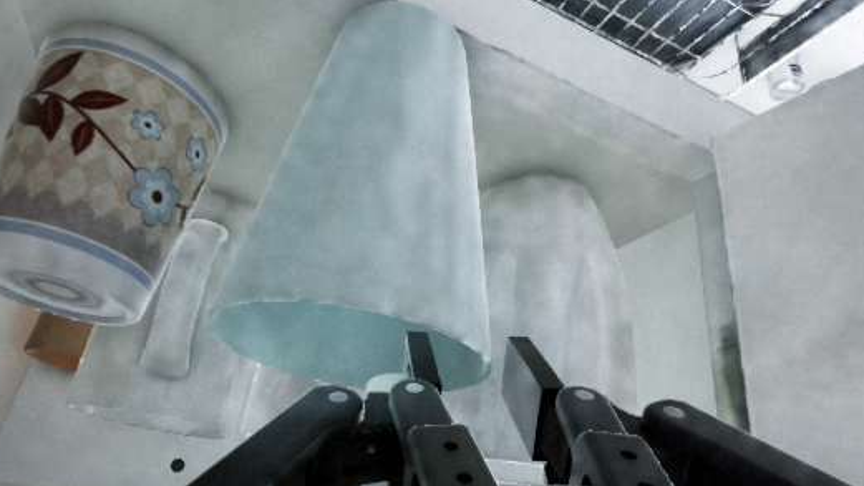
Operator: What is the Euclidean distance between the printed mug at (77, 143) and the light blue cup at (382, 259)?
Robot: ~0.149 meters.
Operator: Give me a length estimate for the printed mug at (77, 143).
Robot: ~0.132 meters.
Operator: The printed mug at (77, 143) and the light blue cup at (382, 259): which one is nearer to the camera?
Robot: The light blue cup.
